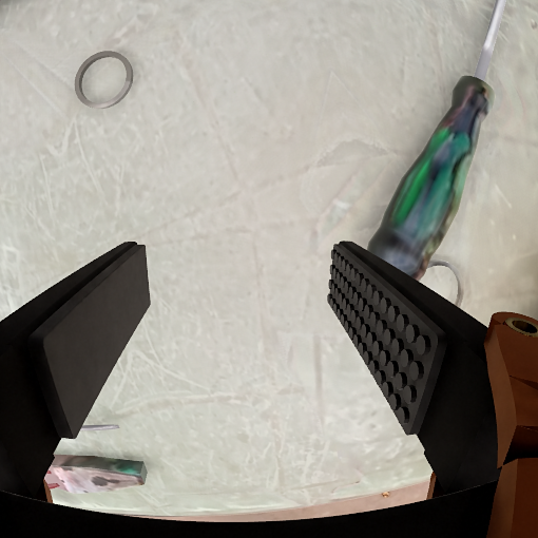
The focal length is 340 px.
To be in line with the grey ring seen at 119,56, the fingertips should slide 6 centimetres to the left.
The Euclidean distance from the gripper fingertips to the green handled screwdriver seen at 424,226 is 9 centimetres.
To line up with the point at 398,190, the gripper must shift right.
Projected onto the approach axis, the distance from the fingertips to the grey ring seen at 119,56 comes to 5 centimetres.
